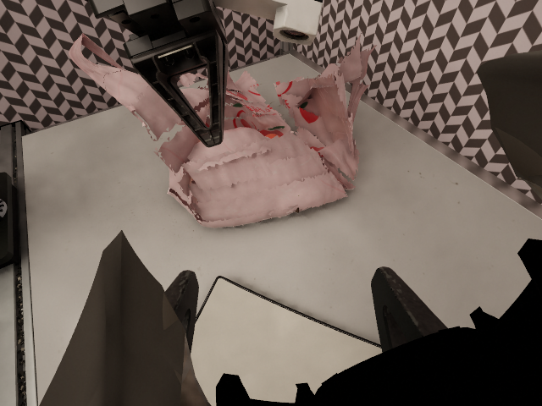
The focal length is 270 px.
Prompt: The spot at <149, 25> or the spot at <284, 274>: which one is nearer the fingertips? Reply in plain English.
Response: The spot at <149, 25> sits closer.

Prompt: For alignment with the spot at <246, 181>, what lateral step should the arm take? Reply in plain English.
Response: That's 41 mm to the left.

Prompt: What forward advance puts the fingertips level with the pink bag at <273, 177>? Reply in plain English.
Response: The pink bag at <273, 177>: 256 mm.

Prompt: In the approach direction, what's the distance between the fingertips and the spot at <246, 181>? Reply in plain English.
Response: Approx. 243 mm.

